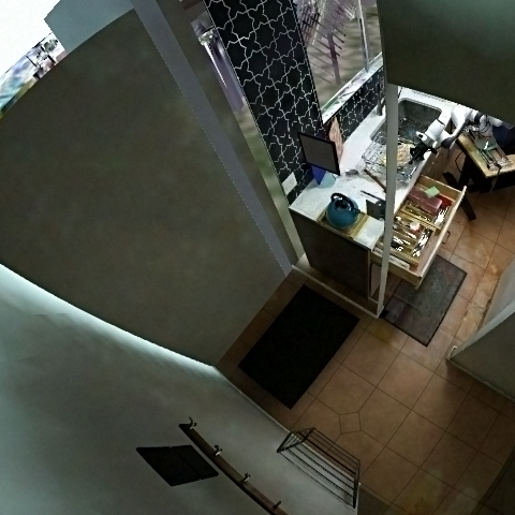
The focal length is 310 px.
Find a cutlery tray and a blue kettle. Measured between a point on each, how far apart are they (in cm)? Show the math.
Cutlery tray: pixel (401, 254), depth ≈ 184.5 cm
Blue kettle: pixel (333, 216), depth ≈ 179.9 cm
Difference in the image plane ≈ 51.8 cm
Depth difference = 184.5 − 179.9 = 4.6 cm
Distance = √(difference in the image plane² + depth difference²) = √(51.8² + 4.6²) = 52.0 cm
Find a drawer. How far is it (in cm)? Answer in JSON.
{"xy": [421, 273], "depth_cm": 165.4}
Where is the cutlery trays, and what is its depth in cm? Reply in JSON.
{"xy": [403, 209], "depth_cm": 199.2}
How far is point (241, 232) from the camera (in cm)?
206.0
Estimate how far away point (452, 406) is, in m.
1.919
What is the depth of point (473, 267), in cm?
237.6
